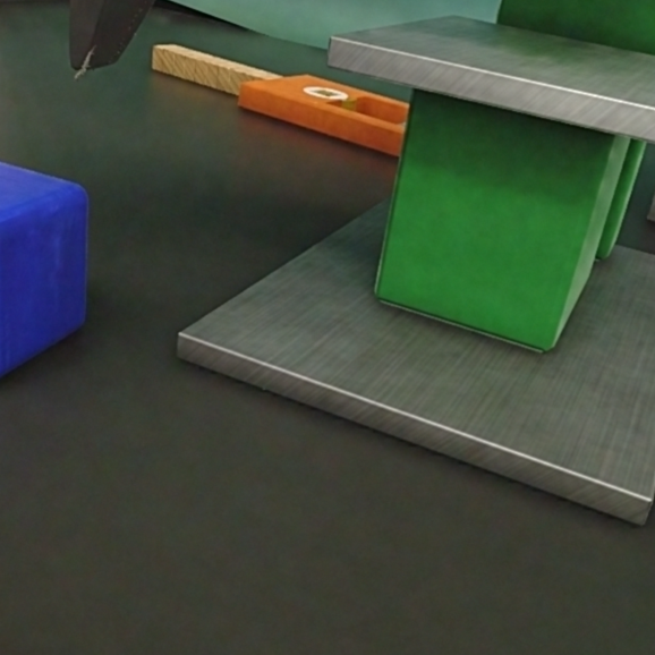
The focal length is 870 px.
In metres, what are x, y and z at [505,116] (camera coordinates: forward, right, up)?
(0.221, 0.045, 0.054)

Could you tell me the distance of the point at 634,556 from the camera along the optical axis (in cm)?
18.1

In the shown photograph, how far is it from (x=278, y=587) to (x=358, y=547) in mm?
20

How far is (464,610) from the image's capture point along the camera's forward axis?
0.159m

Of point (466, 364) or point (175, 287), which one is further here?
point (175, 287)

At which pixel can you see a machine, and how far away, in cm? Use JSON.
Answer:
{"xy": [440, 333], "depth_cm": 24.4}

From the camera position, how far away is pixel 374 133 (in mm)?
444

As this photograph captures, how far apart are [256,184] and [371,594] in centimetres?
24.1

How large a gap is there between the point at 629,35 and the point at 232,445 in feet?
0.638

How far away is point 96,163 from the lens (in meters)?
0.363

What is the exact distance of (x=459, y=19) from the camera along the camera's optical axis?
0.952ft

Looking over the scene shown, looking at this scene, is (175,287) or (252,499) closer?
(252,499)

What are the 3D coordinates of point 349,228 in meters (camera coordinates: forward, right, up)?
(0.312, 0.008, 0.035)

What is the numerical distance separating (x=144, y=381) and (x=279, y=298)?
51mm

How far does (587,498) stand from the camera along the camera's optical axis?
191mm

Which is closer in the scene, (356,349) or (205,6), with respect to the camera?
(356,349)

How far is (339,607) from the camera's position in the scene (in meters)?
0.155

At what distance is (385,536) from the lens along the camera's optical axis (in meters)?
0.175
